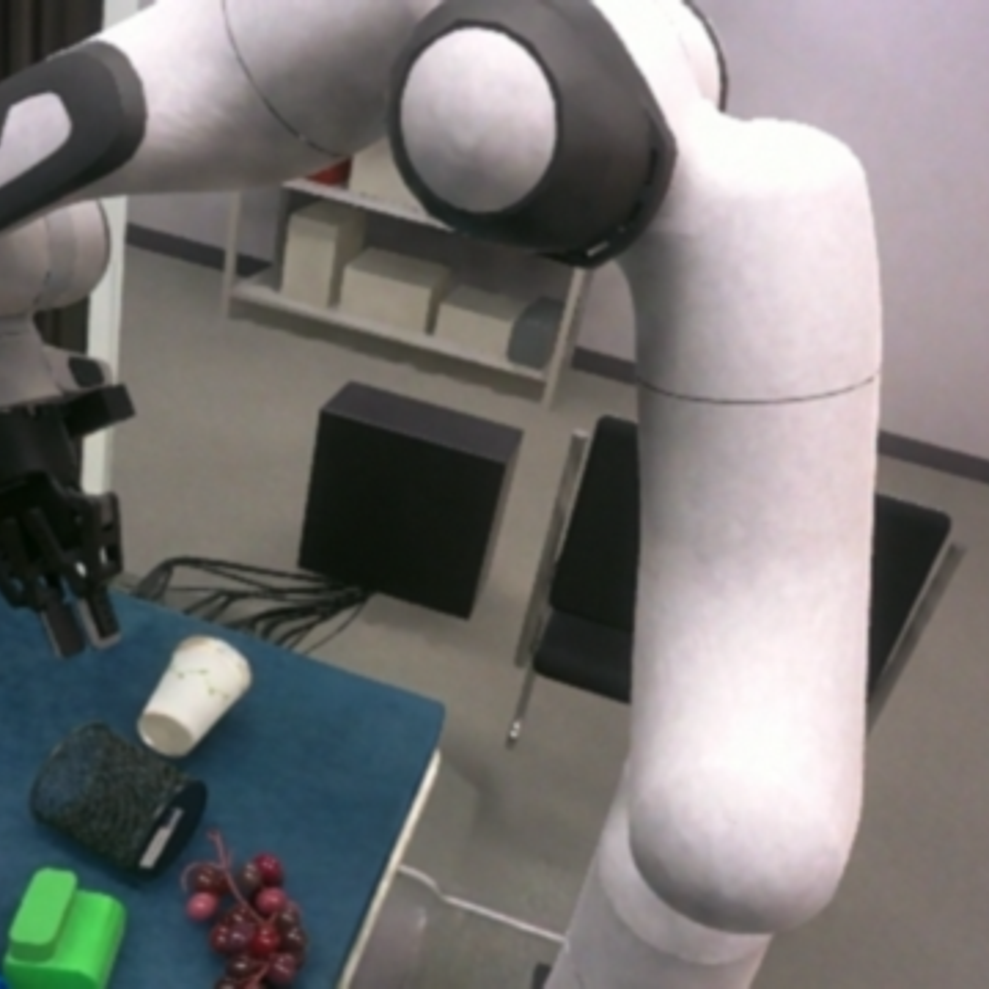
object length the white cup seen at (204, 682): 108mm
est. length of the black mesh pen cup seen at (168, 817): 129mm
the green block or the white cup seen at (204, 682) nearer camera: the green block
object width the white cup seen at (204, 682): 60mm
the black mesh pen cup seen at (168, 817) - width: 87mm
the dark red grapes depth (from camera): 760mm
